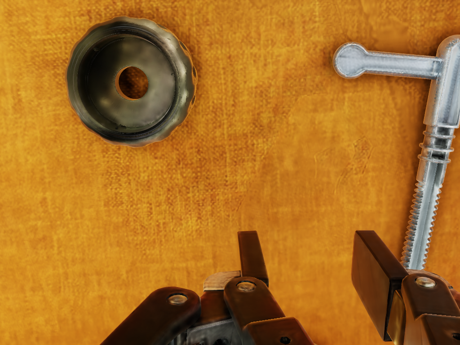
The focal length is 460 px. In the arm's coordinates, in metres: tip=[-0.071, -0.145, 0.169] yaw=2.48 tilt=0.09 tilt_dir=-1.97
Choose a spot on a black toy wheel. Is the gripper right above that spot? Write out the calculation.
Black toy wheel: at (106, 65)
Spot straight below the gripper: (278, 201)
Error right in the picture ≈ -0.083 m
Error up in the picture ≈ 0.071 m
Picture right, in the arm's axes = (cos(yaw), sin(yaw)) = (cos(2.48), sin(2.48)) = (-0.789, 0.614)
Picture up, in the arm's axes = (-sin(yaw), cos(yaw)) = (-0.614, -0.789)
Move = error right × picture right + error up × picture up = -0.083 × (-0.789, 0.614) + 0.071 × (-0.614, -0.789) = (0.022, -0.107) m
New position = tip + move = (-0.071, -0.145) + (0.022, -0.107) = (-0.049, -0.252) m
Distance to move = √(0.022² + (-0.107)²) = 0.109 m
Lined up (within 0.02 m)? 0.109 ≥ 0.02, so no
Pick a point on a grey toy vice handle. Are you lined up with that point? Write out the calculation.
Grey toy vice handle: at (436, 143)
Spot straight below the gripper: (278, 201)
Error right in the picture ≈ 0.079 m
Error up in the picture ≈ 0.032 m
Picture right, in the arm's axes = (cos(yaw), sin(yaw)) = (cos(2.48), sin(2.48)) = (-0.789, 0.614)
Picture up, in the arm's axes = (-sin(yaw), cos(yaw)) = (-0.614, -0.789)
Move = error right × picture right + error up × picture up = 0.079 × (-0.789, 0.614) + 0.032 × (-0.614, -0.789) = (-0.082, 0.023) m
New position = tip + move = (-0.071, -0.145) + (-0.082, 0.023) = (-0.153, -0.122) m
Distance to move = √((-0.082)² + 0.023²) = 0.085 m
Lined up (within 0.02 m)? 0.085 ≥ 0.02, so no
